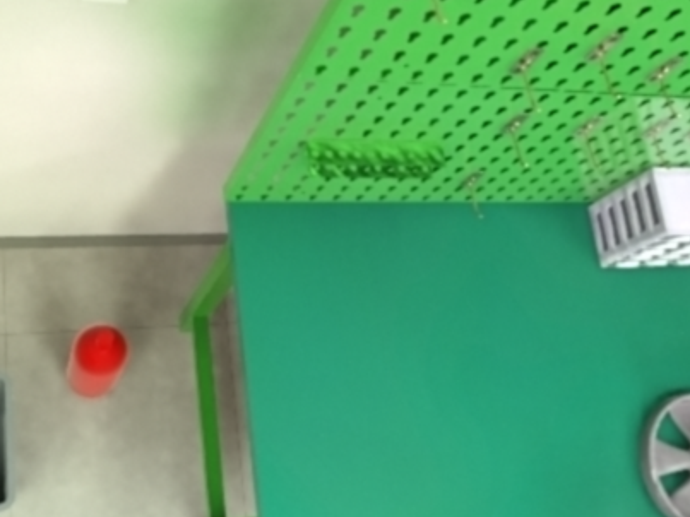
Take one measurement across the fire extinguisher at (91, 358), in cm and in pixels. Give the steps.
Actual span ≈ 13.5 cm
Edges: (71, 348), (121, 373)
Apparent span = √((121 − 71)² + (373 − 348)²) = 56 px
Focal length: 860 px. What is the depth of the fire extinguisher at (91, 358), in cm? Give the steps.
Distance from the camera = focal length × actual span ÷ apparent span = 860 × 13.5 ÷ 56 = 207.3 cm
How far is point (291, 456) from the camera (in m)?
1.578
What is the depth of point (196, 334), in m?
2.266
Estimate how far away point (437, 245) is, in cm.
181.1
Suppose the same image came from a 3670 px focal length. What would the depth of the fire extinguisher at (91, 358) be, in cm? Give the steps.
Distance from the camera = focal length × actual span ÷ apparent span = 3670 × 13.5 ÷ 56 = 884.7 cm
